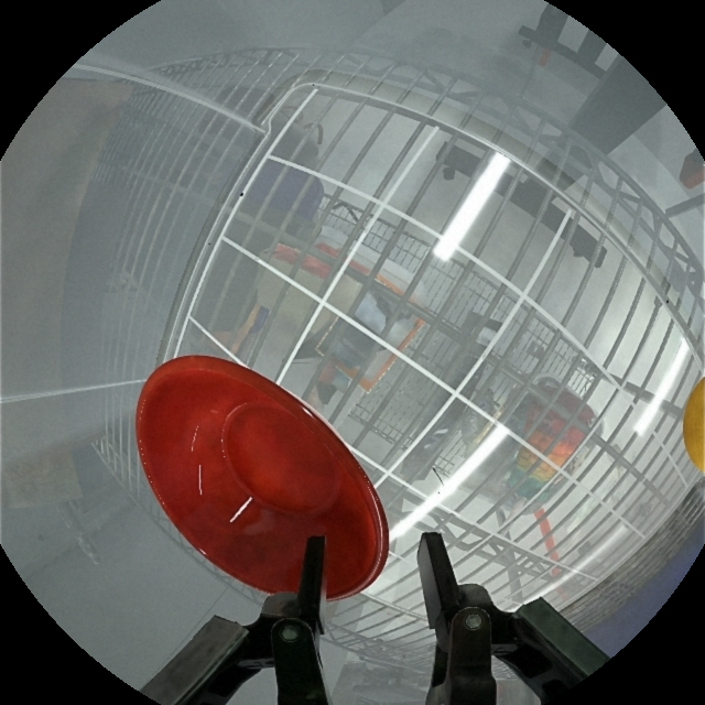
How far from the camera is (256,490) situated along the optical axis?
0.569 feet

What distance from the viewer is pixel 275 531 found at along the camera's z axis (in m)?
0.163

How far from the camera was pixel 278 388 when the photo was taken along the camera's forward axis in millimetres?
94

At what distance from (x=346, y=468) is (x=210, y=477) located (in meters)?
0.136

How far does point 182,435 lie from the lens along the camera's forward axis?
154mm

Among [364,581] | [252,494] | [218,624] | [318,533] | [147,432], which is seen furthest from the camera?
[252,494]

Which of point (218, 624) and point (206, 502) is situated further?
point (206, 502)

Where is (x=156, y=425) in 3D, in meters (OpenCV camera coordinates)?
(-0.120, 0.045, 0.137)

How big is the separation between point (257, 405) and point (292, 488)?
0.197ft

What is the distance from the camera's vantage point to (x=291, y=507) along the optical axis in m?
0.167

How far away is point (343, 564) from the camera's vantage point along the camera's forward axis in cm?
12.5

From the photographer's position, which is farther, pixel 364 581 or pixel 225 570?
pixel 225 570

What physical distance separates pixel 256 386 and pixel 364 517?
90 millimetres

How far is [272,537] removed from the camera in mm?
160

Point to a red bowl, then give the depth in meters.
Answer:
(284, 457), 0.160 meters

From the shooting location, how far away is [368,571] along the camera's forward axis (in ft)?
0.328

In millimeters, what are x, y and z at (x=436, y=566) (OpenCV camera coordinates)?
(29, 74, 73)

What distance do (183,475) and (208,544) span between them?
53 mm
